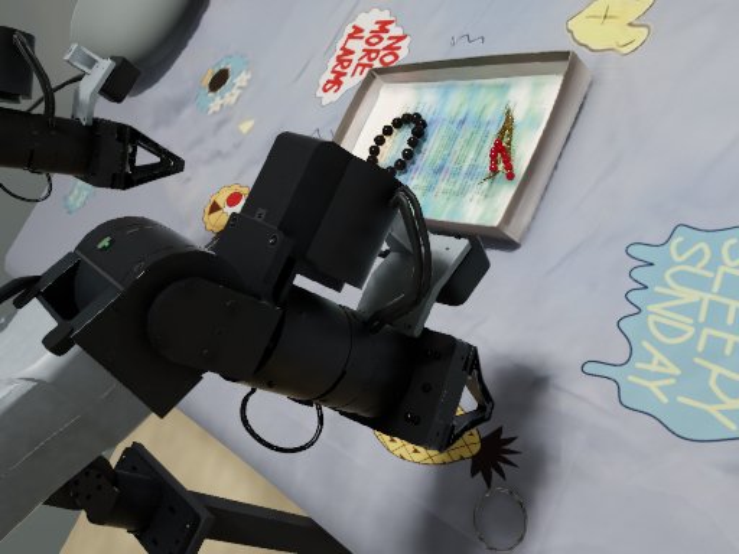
Operator: camera distance: pixel (240,289) less than the black large bead bracelet at (416,132)?
A) Yes B) No
Robot: A
Operator: Tell me how far into the scene the red bead hair clip at (507,124) sits, measured from the camera.
A) 918 millimetres B) 463 millimetres C) 652 millimetres
Robot: C
Operator: In the actual world, the red bead hair clip at (507,124) is how far from the grey cardboard box lid at (553,61)?
A) 20 millimetres B) 141 millimetres C) 73 millimetres D) 38 millimetres
Robot: C
